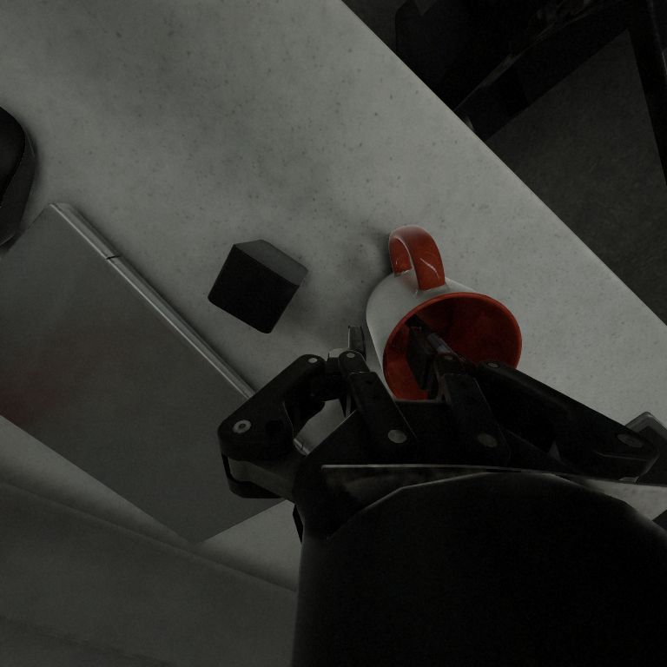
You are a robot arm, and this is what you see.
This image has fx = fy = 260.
The point at column 369, row 193 from the point at column 145, row 235, distance? In cm, please. Answer: 19.3 cm
Of the point at column 451, row 221 and the point at column 663, row 160, which has the smaller depth? Answer: the point at column 451, row 221
i need the depth for the point at column 488, row 223
In cm, please. Answer: 21.6 cm
Please compute the straight-line distance between the point at column 451, row 221 and the point at column 262, row 159. In cm, please. Answer: 15.9 cm
Where along the depth axis is the point at column 262, row 159, counting from the camera? In cm, please. Answer: 20.0 cm
Could you check if the point at column 133, row 325 is closer to the camera than 12 cm? Return a boolean. Answer: false
Give me the direct distance from the point at column 133, row 325 to the point at column 663, row 160. In cm, please. Answer: 52.7 cm
